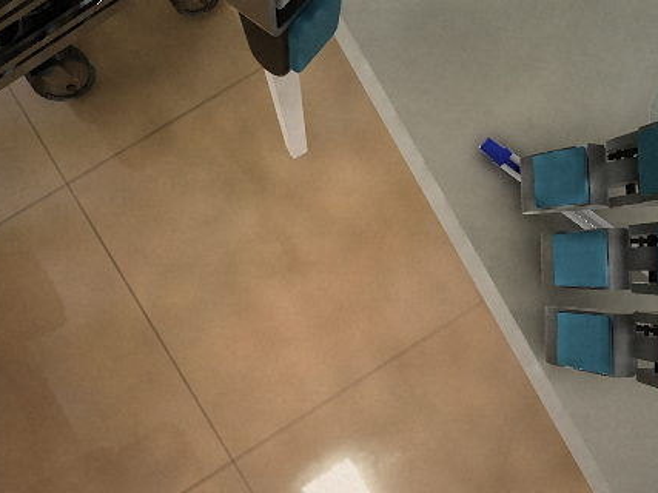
the spot at column 611, row 142 range from camera	143 millimeters
viewer distance to the spot at column 544, row 184	152 millimeters
foreground pick, the spot at column 473, row 276 vs the spot at column 575, row 182	the spot at column 575, row 182
range the spot at column 265, row 63 to the spot at column 570, row 181	123 millimeters
the spot at column 265, row 63 distance to camera	115 millimeters
